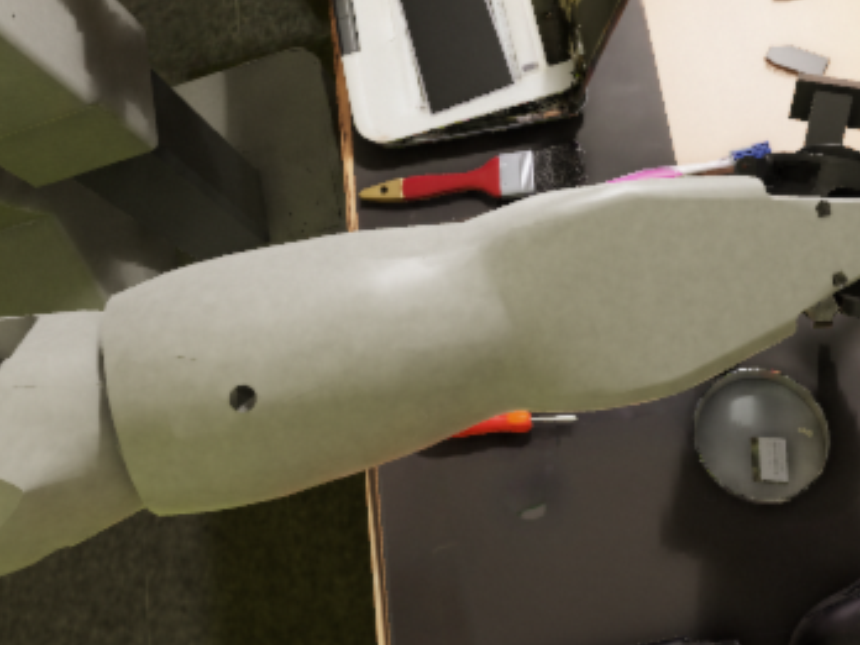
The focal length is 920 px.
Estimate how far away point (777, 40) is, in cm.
75.4
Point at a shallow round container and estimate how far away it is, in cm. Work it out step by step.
Position in the image: (732, 406)
Endpoints: (714, 481), (805, 390)
Size in pixels = √((805 - 714)² + (481 - 390)²) = 129 px
Physical size ≈ 9.1 cm
Distance = focal length × physical size / size in pixels = 920 × 9.1 / 129 = 64.9 cm
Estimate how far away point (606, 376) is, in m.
0.371
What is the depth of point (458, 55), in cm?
78.5
